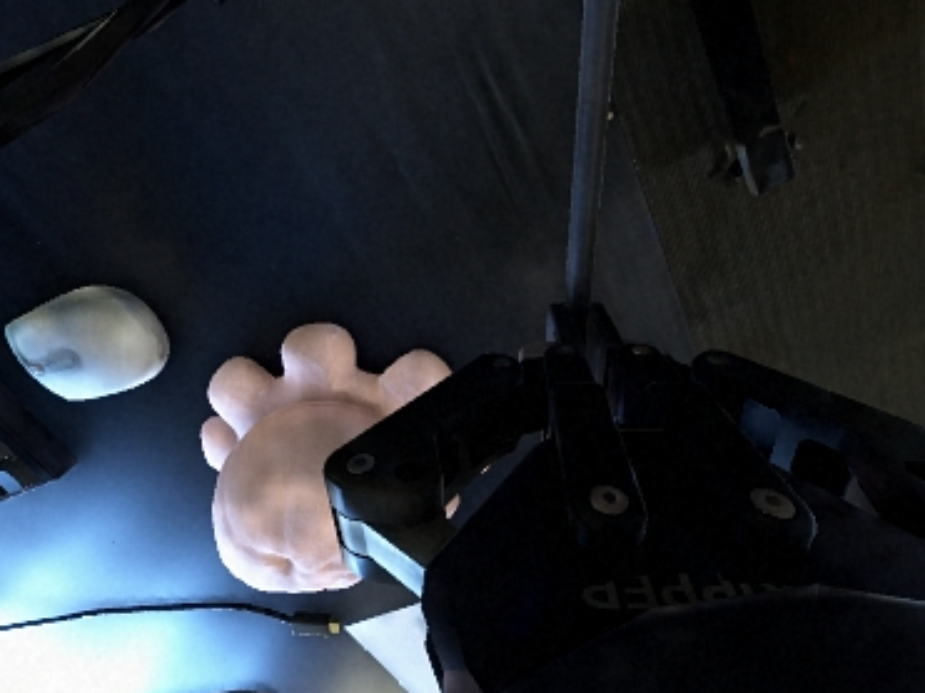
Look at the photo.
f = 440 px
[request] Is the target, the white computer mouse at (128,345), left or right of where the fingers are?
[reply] Left
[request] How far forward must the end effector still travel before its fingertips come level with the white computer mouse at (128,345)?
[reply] Around 2.4 inches
